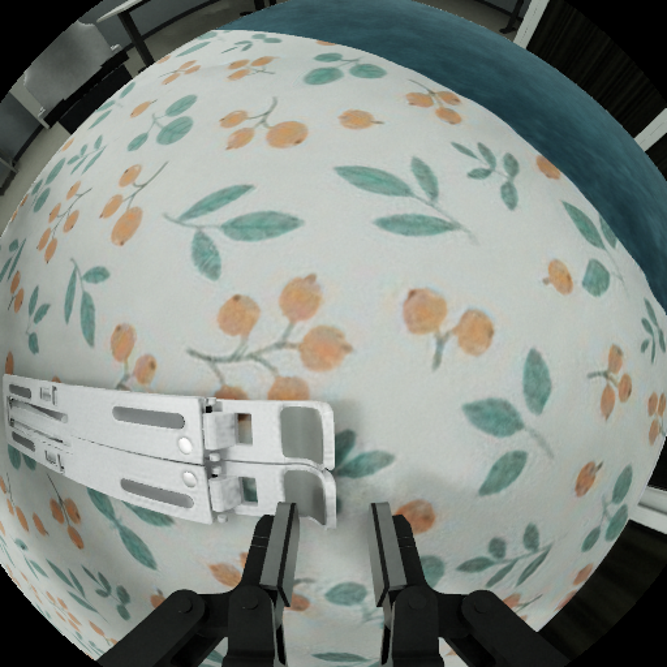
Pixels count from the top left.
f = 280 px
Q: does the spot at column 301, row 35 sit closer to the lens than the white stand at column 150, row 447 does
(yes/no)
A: No.
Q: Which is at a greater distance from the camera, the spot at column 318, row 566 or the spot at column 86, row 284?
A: spot at column 86, row 284
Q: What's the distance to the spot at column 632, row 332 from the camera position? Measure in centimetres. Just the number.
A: 12.5
